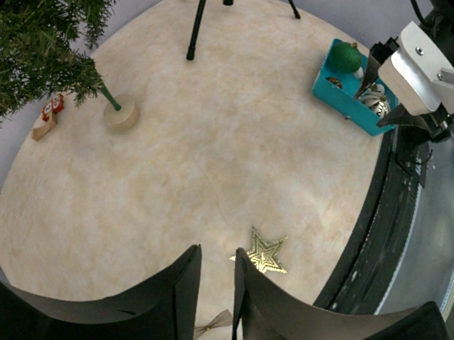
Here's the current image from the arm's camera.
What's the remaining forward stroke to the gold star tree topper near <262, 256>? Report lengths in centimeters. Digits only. 7.1
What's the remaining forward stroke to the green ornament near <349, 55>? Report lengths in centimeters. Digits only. 31.5
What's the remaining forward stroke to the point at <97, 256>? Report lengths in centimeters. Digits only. 5.5
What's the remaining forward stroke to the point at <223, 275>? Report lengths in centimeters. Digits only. 5.2
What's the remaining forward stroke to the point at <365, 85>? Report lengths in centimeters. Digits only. 13.1
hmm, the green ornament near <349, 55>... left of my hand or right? right
